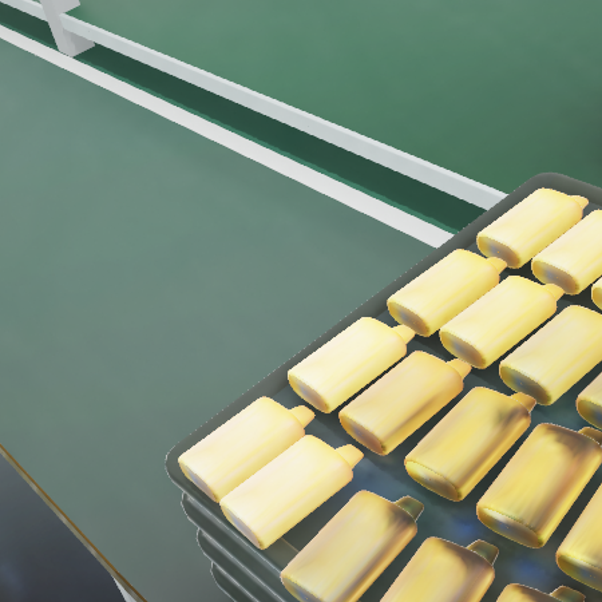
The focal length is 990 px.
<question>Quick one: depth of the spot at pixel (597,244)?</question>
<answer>0.685 meters.</answer>
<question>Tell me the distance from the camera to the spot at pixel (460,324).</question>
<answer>0.649 meters.</answer>
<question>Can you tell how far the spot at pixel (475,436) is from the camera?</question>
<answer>0.571 meters.</answer>
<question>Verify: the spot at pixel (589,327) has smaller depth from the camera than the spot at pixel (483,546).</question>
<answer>No.</answer>
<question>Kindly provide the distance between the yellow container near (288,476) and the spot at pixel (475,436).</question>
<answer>0.112 meters.</answer>
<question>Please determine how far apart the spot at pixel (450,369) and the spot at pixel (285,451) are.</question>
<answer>0.115 meters.</answer>
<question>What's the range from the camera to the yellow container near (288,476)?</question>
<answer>0.582 meters.</answer>
